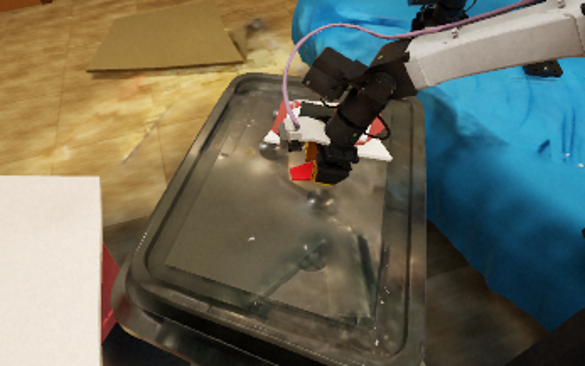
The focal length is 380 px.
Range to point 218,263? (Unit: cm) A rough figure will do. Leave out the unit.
69
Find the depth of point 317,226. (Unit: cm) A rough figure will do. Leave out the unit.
75
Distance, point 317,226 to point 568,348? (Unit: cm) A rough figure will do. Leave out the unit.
44
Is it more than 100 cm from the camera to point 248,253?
No
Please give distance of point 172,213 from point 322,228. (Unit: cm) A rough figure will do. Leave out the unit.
30
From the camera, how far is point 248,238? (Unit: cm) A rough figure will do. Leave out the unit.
73
